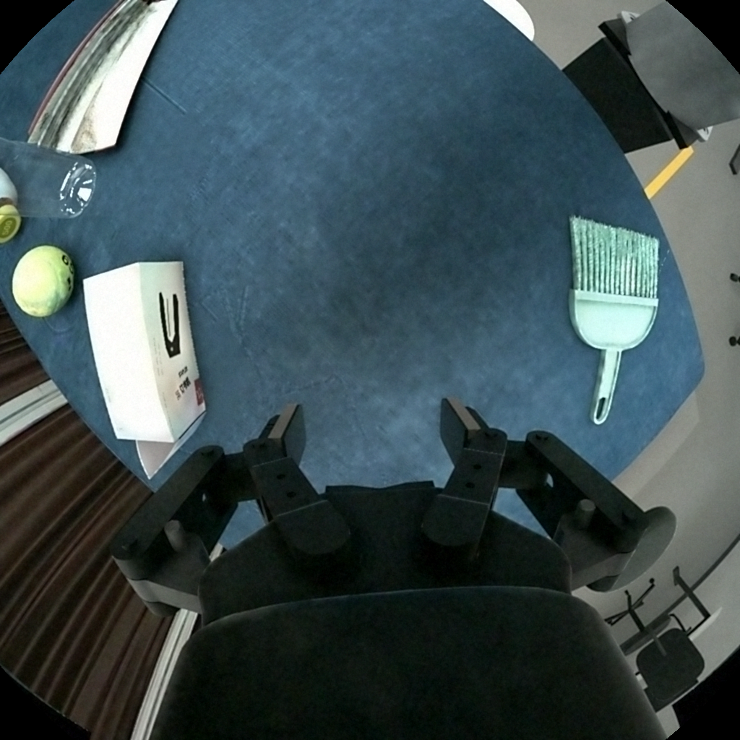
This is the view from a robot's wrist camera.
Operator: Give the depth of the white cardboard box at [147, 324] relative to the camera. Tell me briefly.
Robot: 181 mm from the camera.
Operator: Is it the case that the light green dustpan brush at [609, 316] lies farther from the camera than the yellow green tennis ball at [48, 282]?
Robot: yes
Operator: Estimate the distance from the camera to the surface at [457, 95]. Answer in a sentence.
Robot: I'd estimate 188 mm.
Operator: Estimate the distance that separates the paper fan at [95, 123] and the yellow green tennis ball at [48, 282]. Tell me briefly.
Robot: ~152 mm
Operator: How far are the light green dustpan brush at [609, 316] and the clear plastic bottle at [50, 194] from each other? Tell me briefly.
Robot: 494 mm
